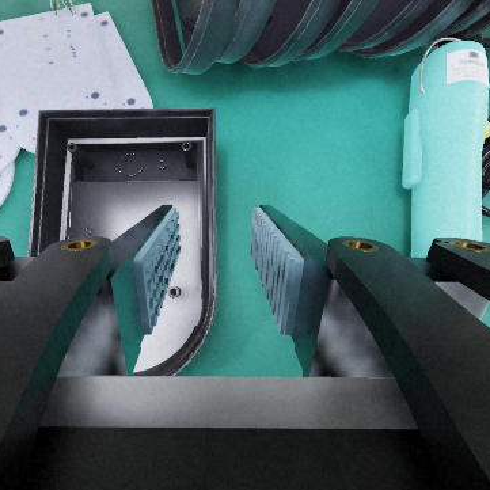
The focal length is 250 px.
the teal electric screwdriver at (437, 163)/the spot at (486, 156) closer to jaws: The teal electric screwdriver at (437, 163)
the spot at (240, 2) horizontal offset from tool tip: 15 mm right
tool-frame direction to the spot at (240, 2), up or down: Up
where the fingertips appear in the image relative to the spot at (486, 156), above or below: Below
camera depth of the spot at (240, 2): 153 mm
